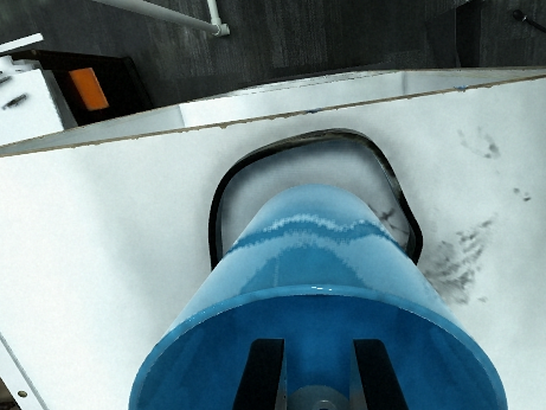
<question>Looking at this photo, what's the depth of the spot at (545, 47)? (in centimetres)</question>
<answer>123 centimetres.</answer>
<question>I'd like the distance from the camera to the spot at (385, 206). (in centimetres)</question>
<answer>14 centimetres.</answer>
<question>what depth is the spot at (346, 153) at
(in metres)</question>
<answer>0.13 metres.</answer>
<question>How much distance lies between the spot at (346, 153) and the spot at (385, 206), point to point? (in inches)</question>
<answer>1 inch.</answer>
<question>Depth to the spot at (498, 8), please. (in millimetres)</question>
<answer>1207 millimetres.</answer>
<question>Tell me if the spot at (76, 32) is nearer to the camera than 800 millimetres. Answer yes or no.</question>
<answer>No.</answer>
